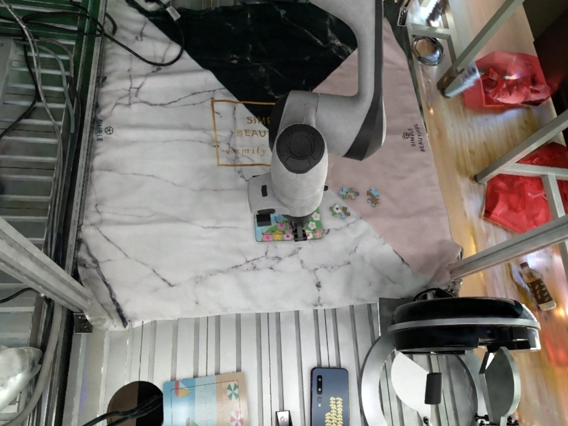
> From the camera, how far is the smartphone at (325, 381)?
Looks like 82 centimeters.
> Nearer to camera: the black ring at (459, 323), or the spot at pixel (120, 1)?
It looks like the black ring at (459, 323) is nearer.
> How long would a straight line from the smartphone at (325, 381) to the spot at pixel (207, 136) be?
Around 58 centimeters.
